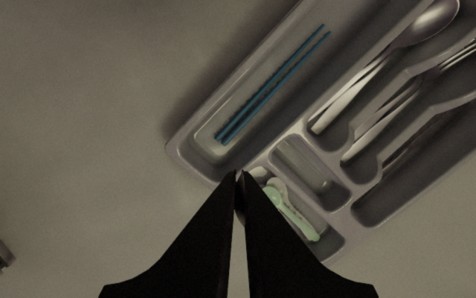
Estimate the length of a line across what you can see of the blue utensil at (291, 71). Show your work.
True span ≈ 18.1 cm
Opposite edges: (222, 144), (330, 31)
Span in the image = sqrt((330 - 222)^2 + (144 - 31)^2) = 156 px
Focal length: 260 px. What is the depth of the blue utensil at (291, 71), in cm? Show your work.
Depth = focal length * true span / span in the image = 260 * 18.1 / 156 = 30.2 cm
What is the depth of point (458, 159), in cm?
33.1
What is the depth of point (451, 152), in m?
0.342
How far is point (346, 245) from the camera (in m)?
0.361
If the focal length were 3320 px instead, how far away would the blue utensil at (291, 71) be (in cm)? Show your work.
Depth = focal length * true span / span in the image = 3320 * 18.1 / 156 = 385.2 cm
